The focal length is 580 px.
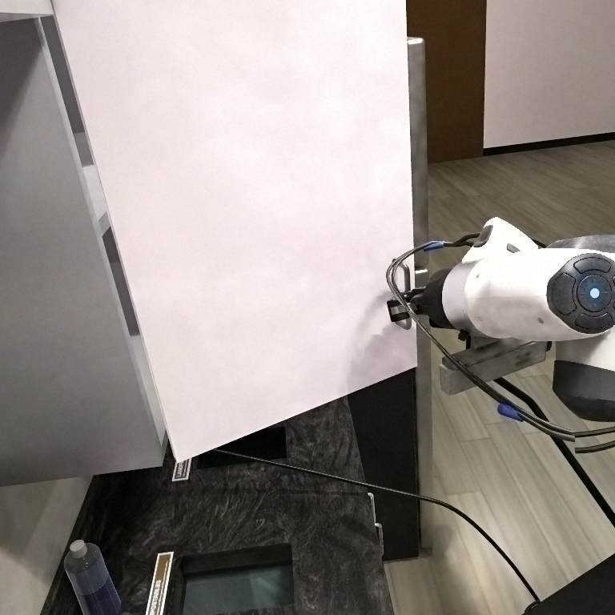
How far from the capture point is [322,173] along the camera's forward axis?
2.373ft

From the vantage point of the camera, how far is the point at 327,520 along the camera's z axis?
1.260 metres

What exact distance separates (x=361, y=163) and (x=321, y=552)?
81.4 cm

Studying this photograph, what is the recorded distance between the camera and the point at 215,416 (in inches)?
30.62

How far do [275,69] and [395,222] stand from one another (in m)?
0.264

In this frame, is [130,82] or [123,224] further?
[123,224]

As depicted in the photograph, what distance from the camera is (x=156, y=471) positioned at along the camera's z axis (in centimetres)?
146.4

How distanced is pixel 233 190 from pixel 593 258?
0.389 meters

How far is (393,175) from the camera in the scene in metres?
0.773

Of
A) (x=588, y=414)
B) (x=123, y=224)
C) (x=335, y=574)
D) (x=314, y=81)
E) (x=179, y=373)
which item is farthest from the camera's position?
(x=335, y=574)

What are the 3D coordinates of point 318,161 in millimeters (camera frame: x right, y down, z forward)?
(13, -180, 715)

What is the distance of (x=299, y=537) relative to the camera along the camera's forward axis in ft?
4.021

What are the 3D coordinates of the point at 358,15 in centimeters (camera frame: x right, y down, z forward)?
(5.9, -33.7, 67.3)

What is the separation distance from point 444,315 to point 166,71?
397 millimetres

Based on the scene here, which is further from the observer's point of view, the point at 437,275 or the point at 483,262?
the point at 437,275

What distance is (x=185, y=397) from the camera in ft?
2.448

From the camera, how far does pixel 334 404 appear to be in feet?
5.348
